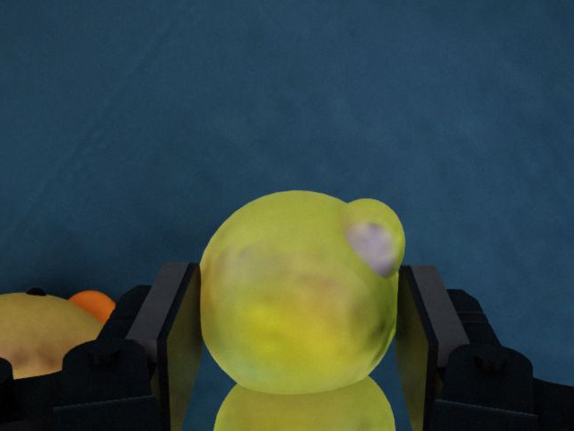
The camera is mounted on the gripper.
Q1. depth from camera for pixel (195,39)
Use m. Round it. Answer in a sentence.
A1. Relative to the camera, pixel (195,39) sits at a depth of 0.30 m.

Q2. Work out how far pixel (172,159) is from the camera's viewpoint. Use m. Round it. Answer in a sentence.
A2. Pixel (172,159) is at a depth of 0.31 m.

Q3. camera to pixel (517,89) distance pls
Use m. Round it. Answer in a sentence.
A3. The camera sees pixel (517,89) at a depth of 0.30 m.

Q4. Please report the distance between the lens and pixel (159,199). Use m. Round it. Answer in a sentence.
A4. Pixel (159,199) lies at roughly 0.32 m from the camera.

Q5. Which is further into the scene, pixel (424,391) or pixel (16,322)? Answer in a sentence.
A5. Out of pixel (424,391) and pixel (16,322), the one further from the camera is pixel (16,322).

